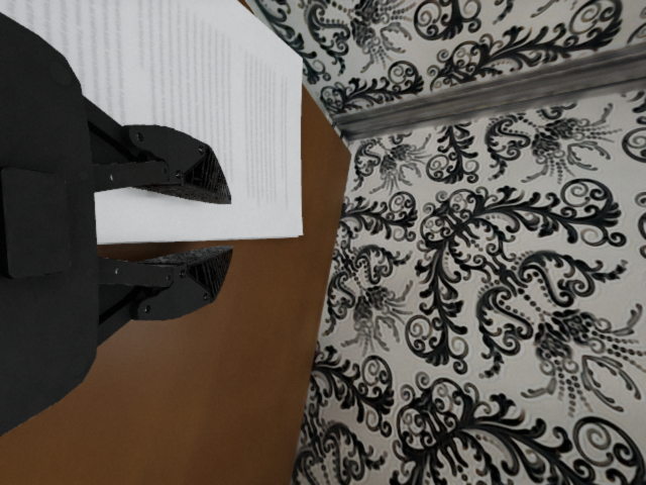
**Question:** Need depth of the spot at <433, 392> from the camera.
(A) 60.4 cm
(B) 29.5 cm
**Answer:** B

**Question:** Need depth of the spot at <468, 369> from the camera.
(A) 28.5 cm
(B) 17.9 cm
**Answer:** A

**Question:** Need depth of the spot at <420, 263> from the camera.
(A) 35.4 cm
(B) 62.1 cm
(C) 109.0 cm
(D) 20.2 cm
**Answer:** A

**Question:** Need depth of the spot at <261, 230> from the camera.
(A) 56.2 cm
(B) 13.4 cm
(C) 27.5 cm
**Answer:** C

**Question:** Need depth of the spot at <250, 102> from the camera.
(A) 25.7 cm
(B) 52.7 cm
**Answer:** A

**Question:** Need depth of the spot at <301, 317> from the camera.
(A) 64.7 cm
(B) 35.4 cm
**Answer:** B

